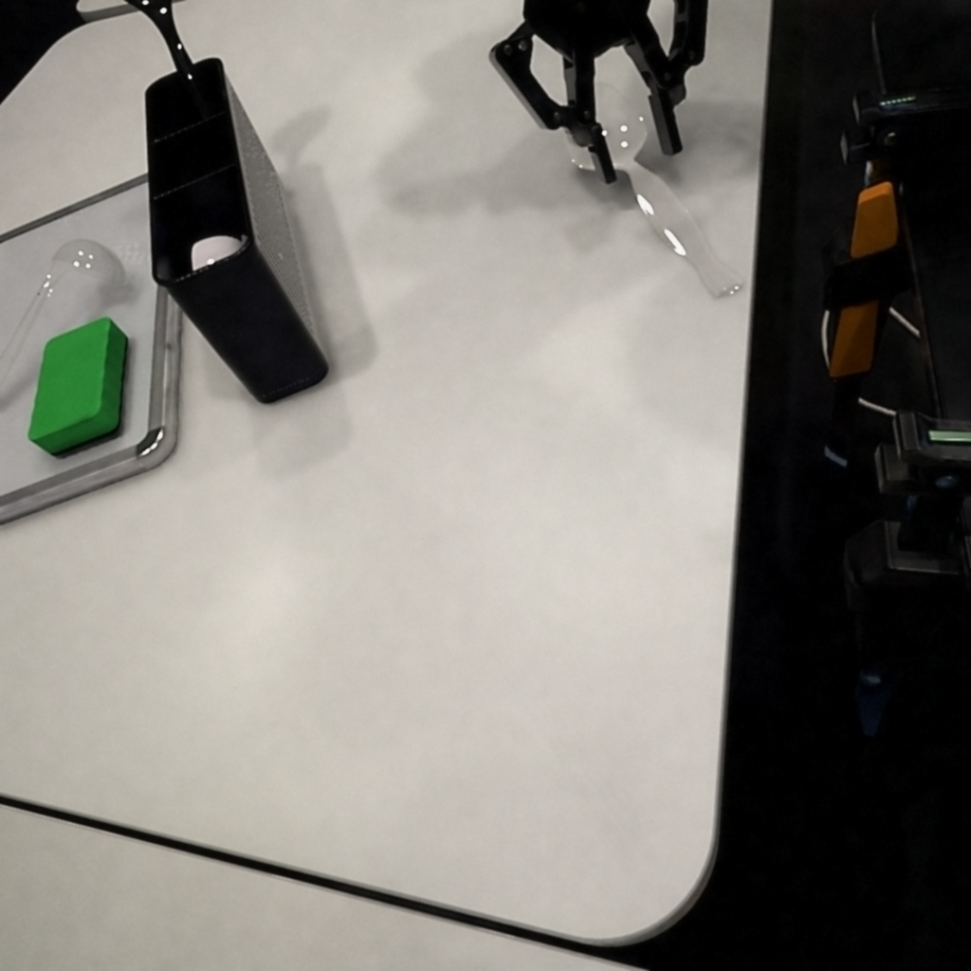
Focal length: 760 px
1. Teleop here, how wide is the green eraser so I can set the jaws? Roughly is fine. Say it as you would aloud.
six centimetres
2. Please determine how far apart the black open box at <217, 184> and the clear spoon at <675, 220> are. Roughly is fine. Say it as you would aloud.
twenty-nine centimetres
